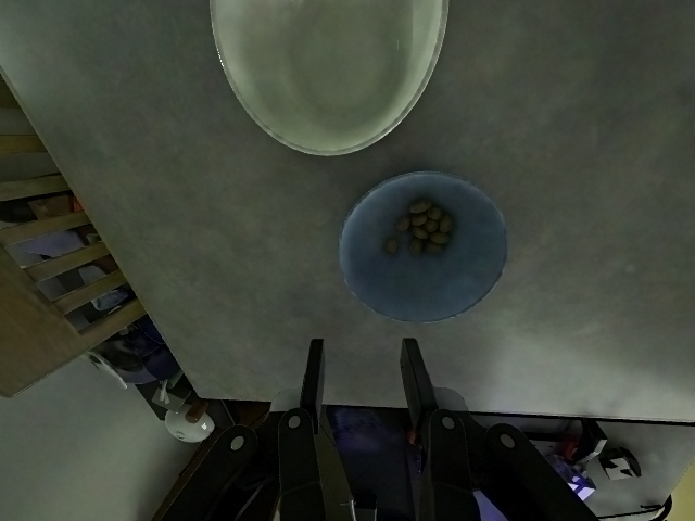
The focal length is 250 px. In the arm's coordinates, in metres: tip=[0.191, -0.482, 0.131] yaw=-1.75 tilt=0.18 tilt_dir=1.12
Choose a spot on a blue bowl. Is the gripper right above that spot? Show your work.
Blue bowl: at (469, 255)
Spot straight below the gripper: (379, 237)
Offset right in the image ~ 0.095 m
Offset up in the image ~ -0.005 m
Image right, in the arm's axes = (cos(yaw), sin(yaw)) = (cos(-1.75), sin(-1.75)) = (-0.178, -0.984)
Image up, in the arm's axes = (-sin(yaw), cos(yaw)) = (0.984, -0.178)
Move = offset right * image right + offset up * image up = 0.095 * (-0.178, -0.984) + (-0.005) * (0.984, -0.178) = (-0.022, -0.093) m
Target = tip + move = (0.191, -0.482) + (-0.022, -0.093) = (0.169, -0.575) m
Length of the move = sqrt((-0.022)**2 + (-0.093)**2) = 0.096 m
Lined up (within 0.02 m)? 0.096 >= 0.02, so no
